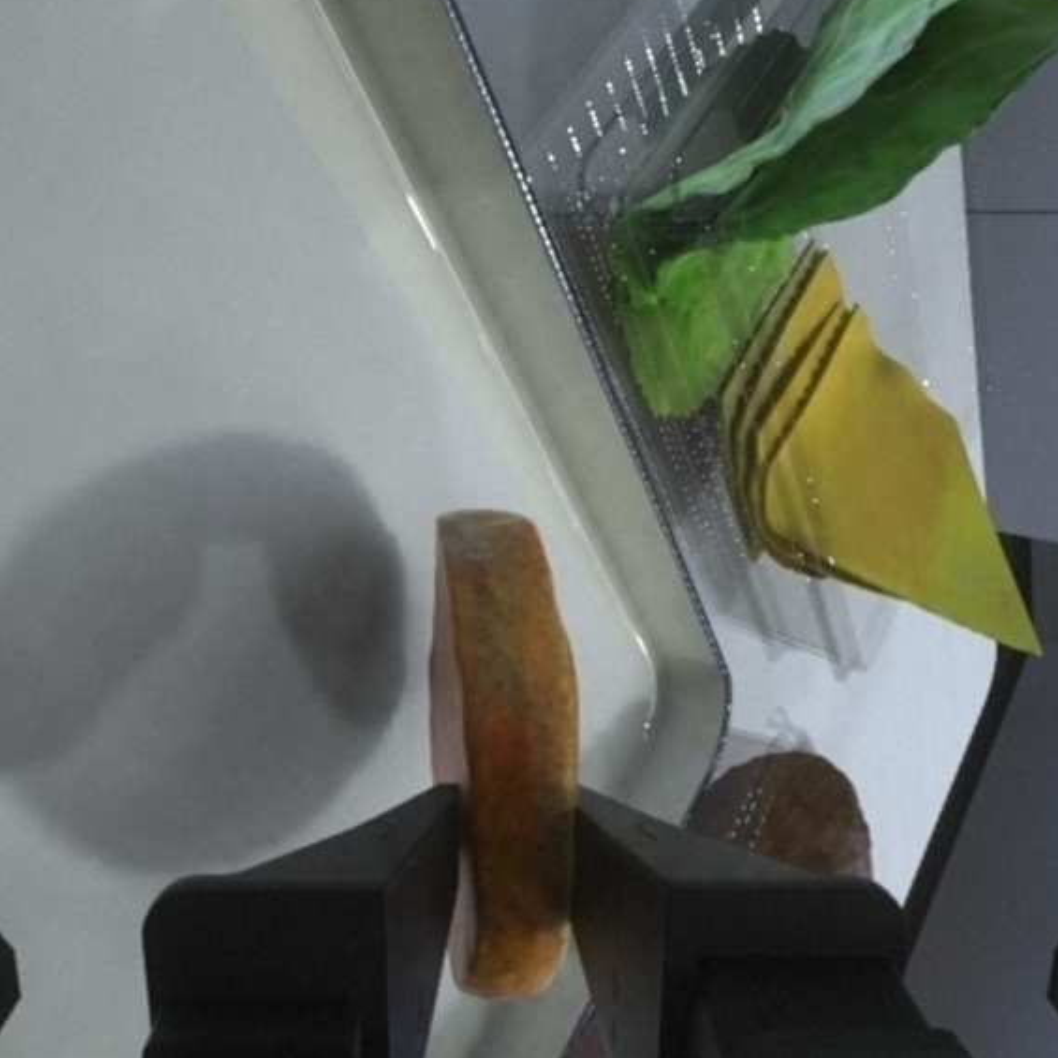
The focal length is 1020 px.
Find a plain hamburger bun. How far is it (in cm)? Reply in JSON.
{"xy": [495, 753], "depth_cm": 16.5}
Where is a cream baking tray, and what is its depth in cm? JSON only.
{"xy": [459, 225], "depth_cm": 24.4}
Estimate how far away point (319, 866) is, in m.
0.13
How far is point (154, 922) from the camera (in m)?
0.12
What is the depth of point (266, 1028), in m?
0.12
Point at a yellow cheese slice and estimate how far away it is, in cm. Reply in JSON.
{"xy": [927, 547], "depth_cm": 34.5}
